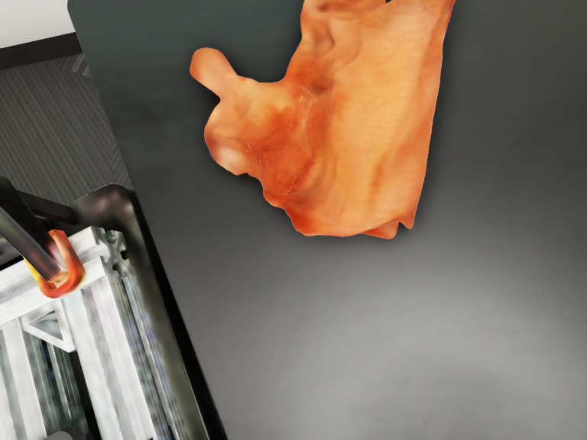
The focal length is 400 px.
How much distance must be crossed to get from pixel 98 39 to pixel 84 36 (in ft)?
0.043

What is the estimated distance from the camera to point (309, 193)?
0.811 feet

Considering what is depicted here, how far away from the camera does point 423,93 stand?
230mm

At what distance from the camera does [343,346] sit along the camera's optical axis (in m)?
0.241

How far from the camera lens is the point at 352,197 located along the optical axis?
226mm

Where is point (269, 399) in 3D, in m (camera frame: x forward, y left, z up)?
(0.244, 0.015, -0.108)

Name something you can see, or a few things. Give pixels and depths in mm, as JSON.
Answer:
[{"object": "orange cloth", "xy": [353, 168], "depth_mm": 230}]

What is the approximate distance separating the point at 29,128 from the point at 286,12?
1406 mm

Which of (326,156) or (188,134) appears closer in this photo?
(326,156)

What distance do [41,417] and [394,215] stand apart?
10.38 inches

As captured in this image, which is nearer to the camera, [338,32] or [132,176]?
[338,32]

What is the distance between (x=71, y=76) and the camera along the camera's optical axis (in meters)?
1.364

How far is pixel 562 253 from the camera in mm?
227

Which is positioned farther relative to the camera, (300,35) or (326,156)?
(300,35)

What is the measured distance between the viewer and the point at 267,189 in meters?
0.243

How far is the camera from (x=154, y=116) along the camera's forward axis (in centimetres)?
29.3

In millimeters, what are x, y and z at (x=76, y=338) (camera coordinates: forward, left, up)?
(274, 147, -80)

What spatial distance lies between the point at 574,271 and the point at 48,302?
33.2 centimetres
